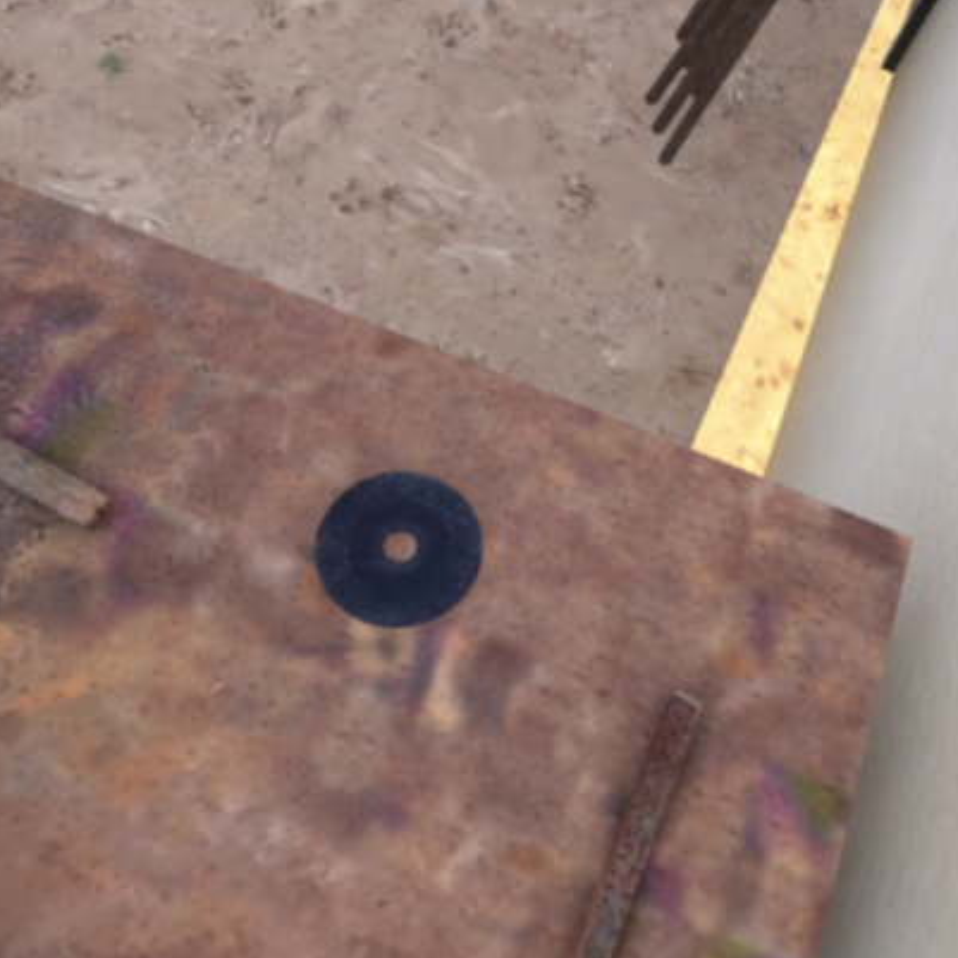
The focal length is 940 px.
i wonder if the black disc at [392, 493] is wider than 6 inches
No.

